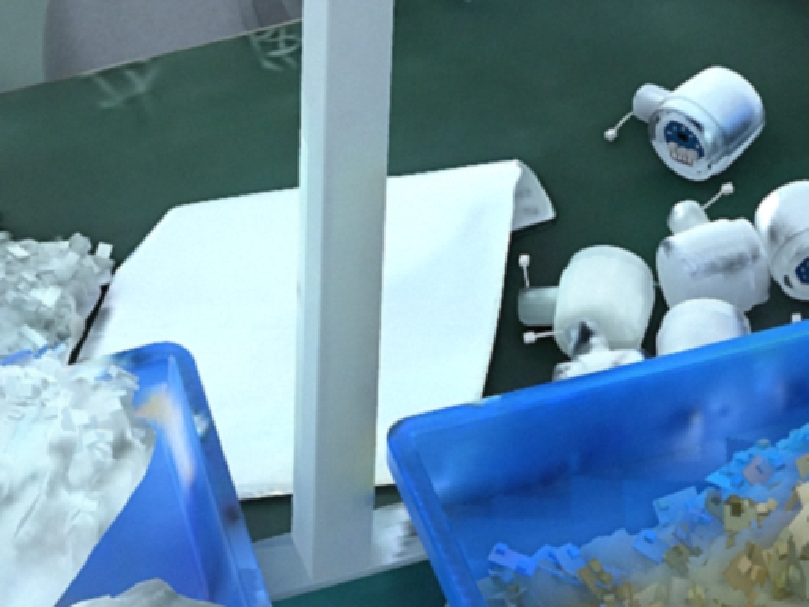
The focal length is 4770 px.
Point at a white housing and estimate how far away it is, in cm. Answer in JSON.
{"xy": [704, 117], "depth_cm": 304.2}
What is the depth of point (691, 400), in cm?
288.1
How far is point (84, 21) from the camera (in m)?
3.854
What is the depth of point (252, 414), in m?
2.930
